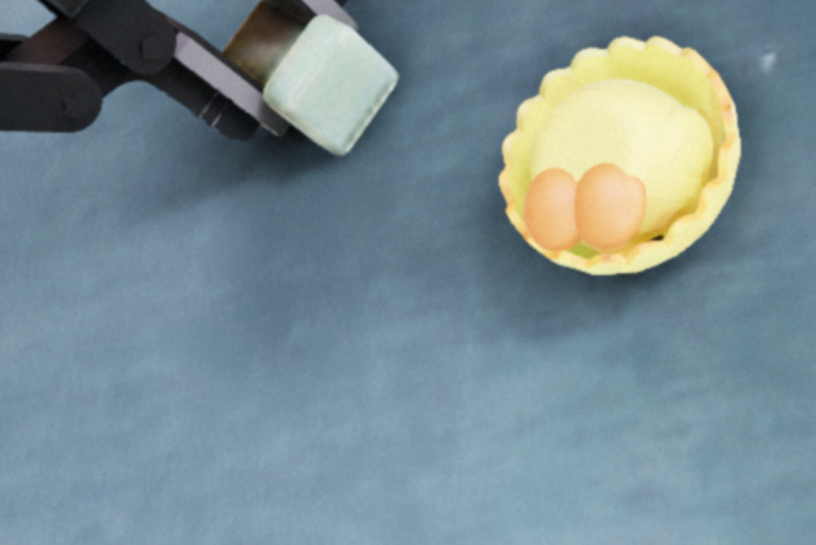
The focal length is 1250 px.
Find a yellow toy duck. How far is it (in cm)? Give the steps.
Position in the image: (625, 192)
Edge pixels: (530, 162), (708, 172)
Size in the image = √((708 − 530)² + (172 − 162)²) = 178 px
True size ≈ 3.2 cm
Distance from the camera = focal length × true size / size in the image = 1250 × 3.2 / 178 = 22.5 cm
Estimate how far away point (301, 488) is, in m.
0.255
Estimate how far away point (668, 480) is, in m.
0.219
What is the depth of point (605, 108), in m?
0.215
